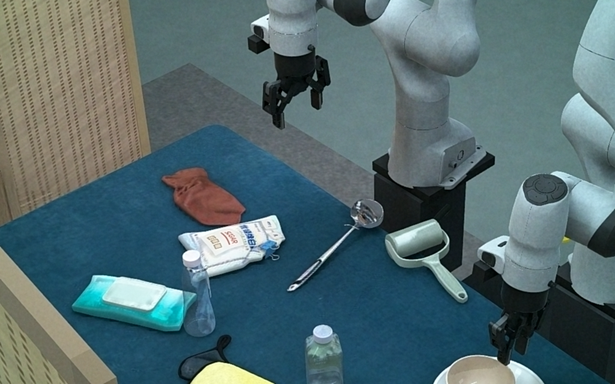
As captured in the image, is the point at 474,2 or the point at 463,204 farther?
the point at 463,204

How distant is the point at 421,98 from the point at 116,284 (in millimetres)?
709

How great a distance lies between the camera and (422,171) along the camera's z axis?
8.741ft

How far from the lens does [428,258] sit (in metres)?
2.486

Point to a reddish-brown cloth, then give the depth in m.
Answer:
[226, 206], 2.658 m

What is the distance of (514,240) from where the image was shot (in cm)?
201.3

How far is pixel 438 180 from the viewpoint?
2673 millimetres

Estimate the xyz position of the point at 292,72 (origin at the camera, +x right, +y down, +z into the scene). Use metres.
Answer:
(-0.026, -0.215, 2.297)

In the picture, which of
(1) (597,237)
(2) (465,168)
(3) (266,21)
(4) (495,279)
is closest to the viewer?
(1) (597,237)

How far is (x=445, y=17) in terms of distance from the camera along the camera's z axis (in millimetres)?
2454

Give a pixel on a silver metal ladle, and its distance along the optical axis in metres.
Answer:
(373, 216), 2.621 metres

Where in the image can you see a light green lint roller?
[417,239]

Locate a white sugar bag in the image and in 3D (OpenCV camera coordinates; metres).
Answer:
[229,239], at (-0.156, 0.095, 2.537)

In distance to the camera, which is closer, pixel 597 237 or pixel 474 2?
pixel 597 237

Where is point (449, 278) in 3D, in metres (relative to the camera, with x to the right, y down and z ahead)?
(0.272, 0.165, 2.450)

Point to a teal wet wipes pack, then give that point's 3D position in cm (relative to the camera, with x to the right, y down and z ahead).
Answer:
(113, 296), at (-36.7, 19.7, 241.3)

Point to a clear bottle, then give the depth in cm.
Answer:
(196, 299), 231.7 cm

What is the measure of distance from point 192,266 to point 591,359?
2.613ft

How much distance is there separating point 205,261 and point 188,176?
0.987 ft

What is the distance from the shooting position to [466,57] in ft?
8.026

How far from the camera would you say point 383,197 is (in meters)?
2.765

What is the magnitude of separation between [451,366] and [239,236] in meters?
0.565

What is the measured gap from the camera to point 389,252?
99.63 inches
